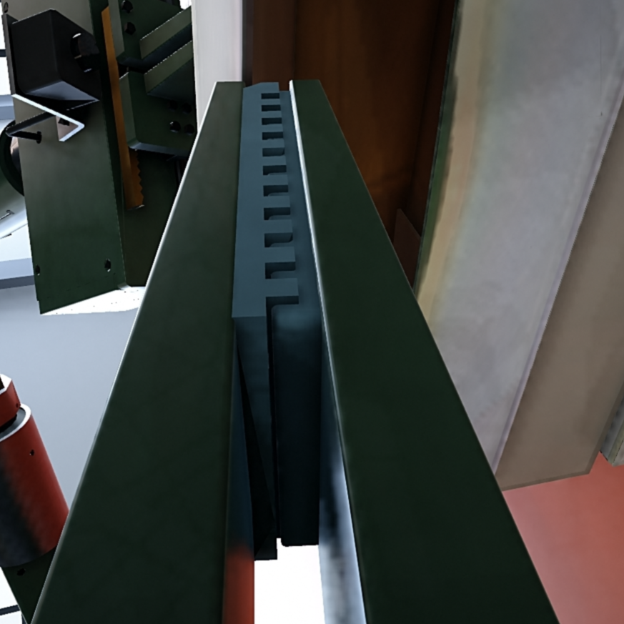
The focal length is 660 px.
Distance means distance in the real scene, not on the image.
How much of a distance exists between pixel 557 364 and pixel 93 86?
175mm

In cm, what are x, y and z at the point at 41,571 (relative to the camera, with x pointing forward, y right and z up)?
(44.0, -18.4, -17.6)

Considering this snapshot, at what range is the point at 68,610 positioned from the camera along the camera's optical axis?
2.3 centimetres

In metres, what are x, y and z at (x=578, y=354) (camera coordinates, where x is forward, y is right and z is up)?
(0.186, 0.075, -0.012)

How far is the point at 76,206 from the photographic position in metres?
0.252

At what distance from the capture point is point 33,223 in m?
0.278

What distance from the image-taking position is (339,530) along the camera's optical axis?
32mm

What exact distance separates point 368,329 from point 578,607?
342mm

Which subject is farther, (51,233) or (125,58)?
(51,233)

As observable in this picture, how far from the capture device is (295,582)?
1.056 metres

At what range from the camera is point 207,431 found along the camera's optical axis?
0.100 feet

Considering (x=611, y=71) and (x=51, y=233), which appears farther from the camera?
(x=51, y=233)

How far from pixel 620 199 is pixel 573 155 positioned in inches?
1.55

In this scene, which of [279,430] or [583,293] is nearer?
[279,430]

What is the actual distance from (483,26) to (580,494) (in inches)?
10.20

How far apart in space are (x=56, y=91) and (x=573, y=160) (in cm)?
17.2

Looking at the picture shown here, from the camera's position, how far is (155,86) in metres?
0.230

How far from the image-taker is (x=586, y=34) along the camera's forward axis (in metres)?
0.111

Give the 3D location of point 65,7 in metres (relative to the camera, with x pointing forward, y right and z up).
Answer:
(0.250, -0.094, 0.116)

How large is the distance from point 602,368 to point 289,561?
3.234ft

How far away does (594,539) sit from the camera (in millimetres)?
301

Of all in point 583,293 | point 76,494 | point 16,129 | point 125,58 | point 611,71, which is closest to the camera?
point 76,494

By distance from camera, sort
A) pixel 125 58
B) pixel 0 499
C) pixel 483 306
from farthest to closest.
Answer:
pixel 0 499
pixel 125 58
pixel 483 306
